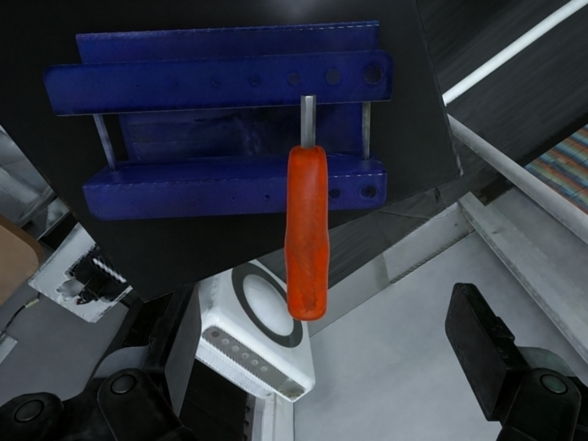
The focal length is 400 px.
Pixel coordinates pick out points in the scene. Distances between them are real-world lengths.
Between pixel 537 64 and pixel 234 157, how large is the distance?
1280 mm

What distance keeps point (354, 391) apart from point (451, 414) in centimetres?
35.5

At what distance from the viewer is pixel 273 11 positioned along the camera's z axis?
0.276 metres

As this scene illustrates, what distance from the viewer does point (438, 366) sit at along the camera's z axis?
1170 mm

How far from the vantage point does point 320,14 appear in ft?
0.911

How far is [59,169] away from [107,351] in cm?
121.7

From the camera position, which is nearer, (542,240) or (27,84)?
(27,84)

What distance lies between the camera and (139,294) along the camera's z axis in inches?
15.35

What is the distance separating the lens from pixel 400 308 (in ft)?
4.734

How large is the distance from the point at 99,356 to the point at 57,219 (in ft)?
1.655

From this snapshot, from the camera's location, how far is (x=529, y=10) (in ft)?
3.746

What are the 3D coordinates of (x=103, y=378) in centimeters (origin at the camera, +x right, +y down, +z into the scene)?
(-4.8, 4.0, 10.2)

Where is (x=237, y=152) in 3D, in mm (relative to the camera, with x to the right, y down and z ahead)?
(-45, -54, 321)

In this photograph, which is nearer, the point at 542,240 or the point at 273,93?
the point at 273,93

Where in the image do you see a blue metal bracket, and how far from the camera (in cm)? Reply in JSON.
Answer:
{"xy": [185, 151], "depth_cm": 32.0}

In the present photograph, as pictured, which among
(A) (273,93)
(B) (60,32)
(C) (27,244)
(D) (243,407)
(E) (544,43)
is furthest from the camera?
(D) (243,407)

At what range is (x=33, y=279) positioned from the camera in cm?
110.3

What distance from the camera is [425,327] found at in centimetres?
130.5
